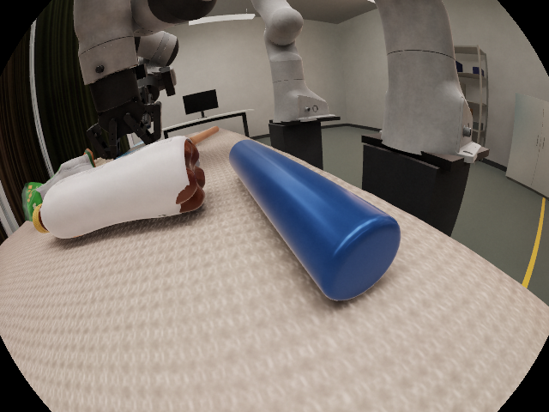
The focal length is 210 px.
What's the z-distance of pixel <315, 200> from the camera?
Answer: about 3.1 inches
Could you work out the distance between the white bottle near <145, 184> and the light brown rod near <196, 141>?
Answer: about 16.2 inches
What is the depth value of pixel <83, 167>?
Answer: about 10.8 inches
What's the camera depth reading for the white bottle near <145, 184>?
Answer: about 4.9 inches
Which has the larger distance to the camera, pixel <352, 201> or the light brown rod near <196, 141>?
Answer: the light brown rod near <196, 141>
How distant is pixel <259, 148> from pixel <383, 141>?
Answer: about 8.6 inches
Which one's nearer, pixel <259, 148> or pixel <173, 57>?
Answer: pixel <259, 148>
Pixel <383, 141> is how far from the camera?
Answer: about 10.8 inches
